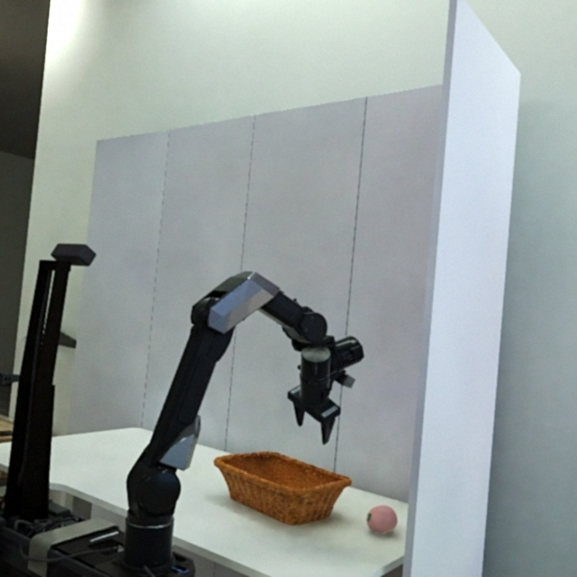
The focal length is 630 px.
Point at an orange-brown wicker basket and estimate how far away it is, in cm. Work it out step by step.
Position in the image: (273, 480)
Edge pixels: (213, 464), (333, 506)
Apparent size = sqrt((333 - 213)**2 + (506 - 464)**2) = 127 px
Real size ~ 28.6 cm
Depth = focal length * real size / apparent size = 630 * 28.6 / 127 = 141.9 cm
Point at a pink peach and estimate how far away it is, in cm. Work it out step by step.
Position in the image: (385, 517)
Edge pixels: (367, 526), (395, 512)
Apparent size = sqrt((395 - 367)**2 + (526 - 512)**2) = 31 px
Real size ~ 6.5 cm
Depth = focal length * real size / apparent size = 630 * 6.5 / 31 = 132.1 cm
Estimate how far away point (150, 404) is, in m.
2.170
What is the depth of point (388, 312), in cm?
162.9
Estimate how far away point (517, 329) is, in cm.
153.5
